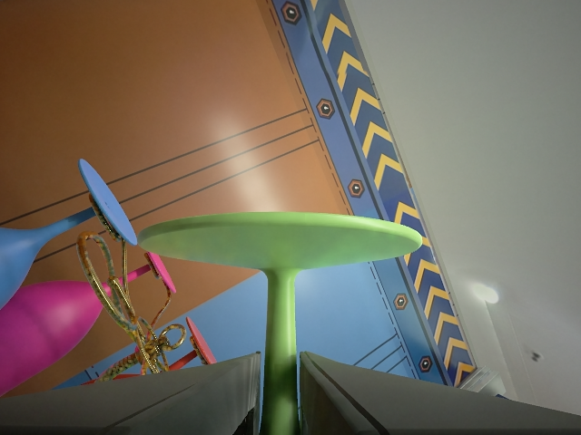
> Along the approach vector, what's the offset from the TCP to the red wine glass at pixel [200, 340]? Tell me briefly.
0.252 m forward.
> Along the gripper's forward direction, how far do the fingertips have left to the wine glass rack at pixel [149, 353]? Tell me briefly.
Around 0.142 m forward.
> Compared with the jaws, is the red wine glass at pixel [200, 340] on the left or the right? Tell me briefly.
Left, that's it.
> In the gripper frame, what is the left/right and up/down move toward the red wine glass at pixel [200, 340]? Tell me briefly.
You'd move 0.098 m left and 0.095 m down.
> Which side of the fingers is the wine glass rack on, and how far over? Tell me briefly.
Roughly 0.103 m left for the wine glass rack.
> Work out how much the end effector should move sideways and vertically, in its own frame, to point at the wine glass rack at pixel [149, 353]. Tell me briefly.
The gripper should go 0.103 m left and 0.059 m down.
